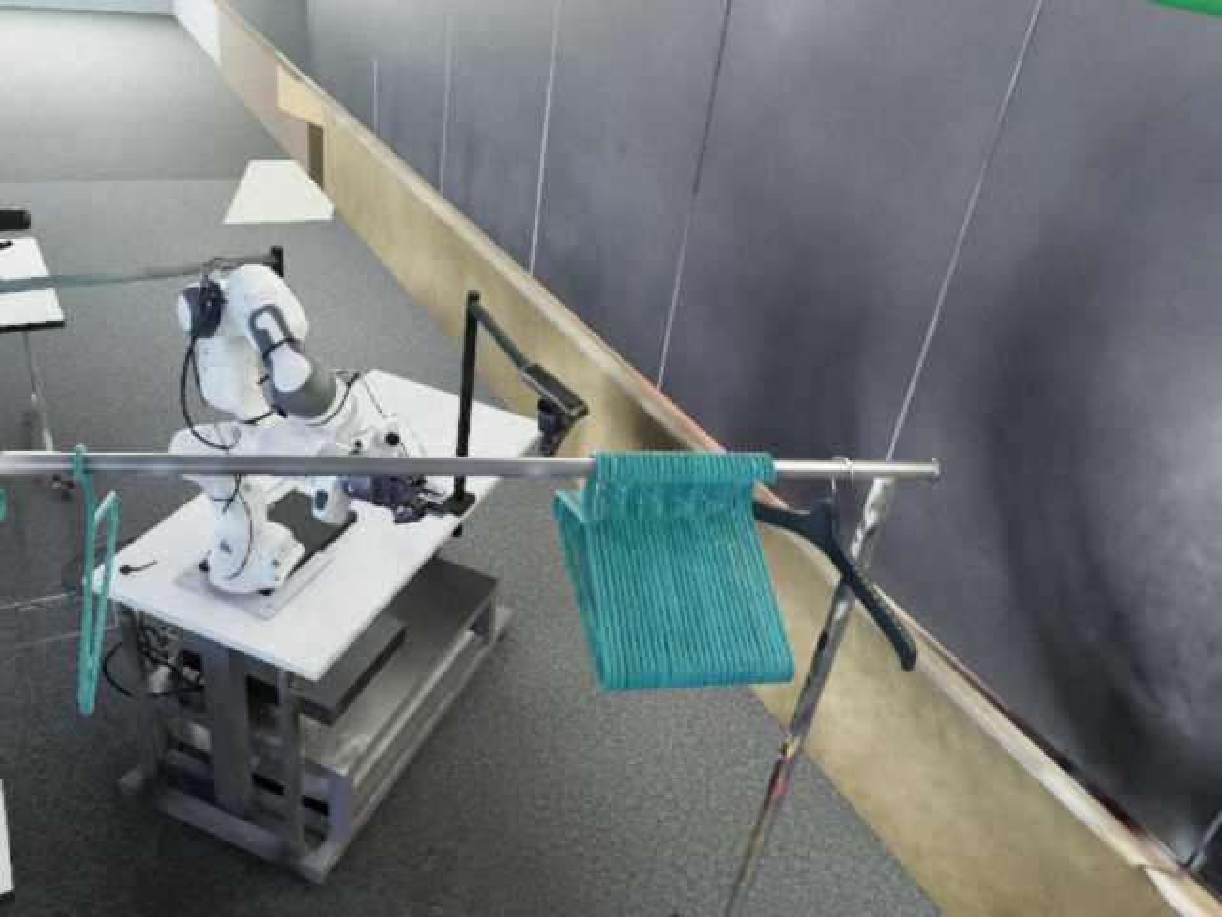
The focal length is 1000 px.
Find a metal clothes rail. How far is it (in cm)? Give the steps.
Location: (335, 467)
Edges: (82, 463), (595, 466)
Apparent size = √((595 - 82)² + (466 - 463)²) = 513 px
Real size ≈ 60.9 cm
Depth = focal length × real size / apparent size = 1000 × 60.9 / 513 = 118.7 cm
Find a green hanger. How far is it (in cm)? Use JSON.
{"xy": [581, 606], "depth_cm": 139.0}
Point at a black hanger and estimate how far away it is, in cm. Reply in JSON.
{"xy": [810, 526], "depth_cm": 146.8}
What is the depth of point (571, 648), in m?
3.340
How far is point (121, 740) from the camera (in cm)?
277.6
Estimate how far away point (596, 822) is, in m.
2.762
